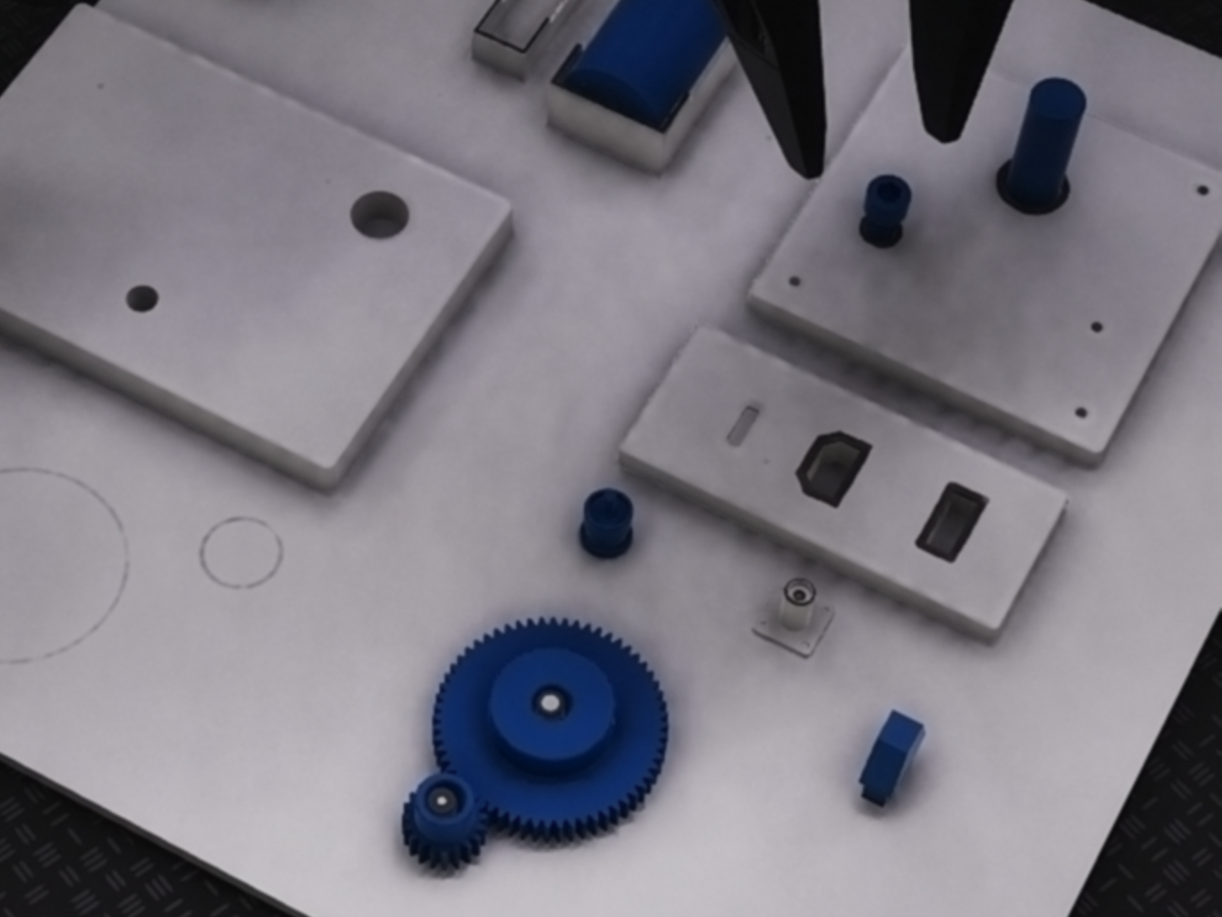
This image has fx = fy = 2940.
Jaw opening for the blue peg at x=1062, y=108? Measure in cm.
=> 1.6 cm
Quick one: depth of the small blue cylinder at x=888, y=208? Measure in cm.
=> 83.9 cm
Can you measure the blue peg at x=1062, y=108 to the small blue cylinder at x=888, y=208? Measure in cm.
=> 5.6 cm
